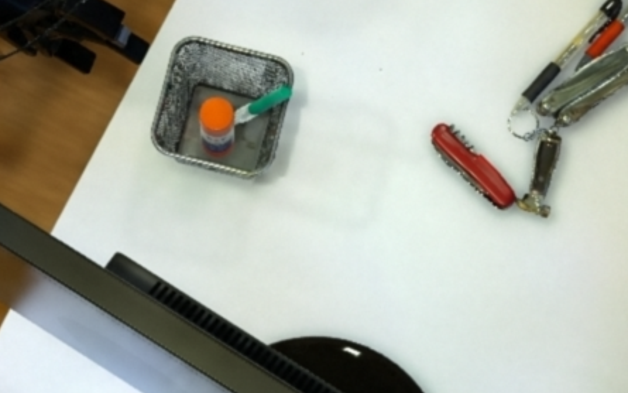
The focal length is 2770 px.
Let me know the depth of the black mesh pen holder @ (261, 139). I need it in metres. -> The black mesh pen holder @ (261, 139) is at a depth of 2.3 m.
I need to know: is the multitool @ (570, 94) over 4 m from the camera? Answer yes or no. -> no
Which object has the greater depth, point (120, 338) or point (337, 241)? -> Of point (120, 338) and point (337, 241), the more remote from the camera is point (337, 241).
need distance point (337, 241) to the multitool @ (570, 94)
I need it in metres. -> From point (337, 241) to the multitool @ (570, 94) it is 0.2 m.
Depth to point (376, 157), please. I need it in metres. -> Looking through the camera, point (376, 157) is about 2.3 m away.
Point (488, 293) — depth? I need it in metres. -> Measured from the camera, point (488, 293) is 2.3 m away.
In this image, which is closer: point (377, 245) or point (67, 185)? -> In the depth comparison of point (377, 245) and point (67, 185), the closer one is point (377, 245).
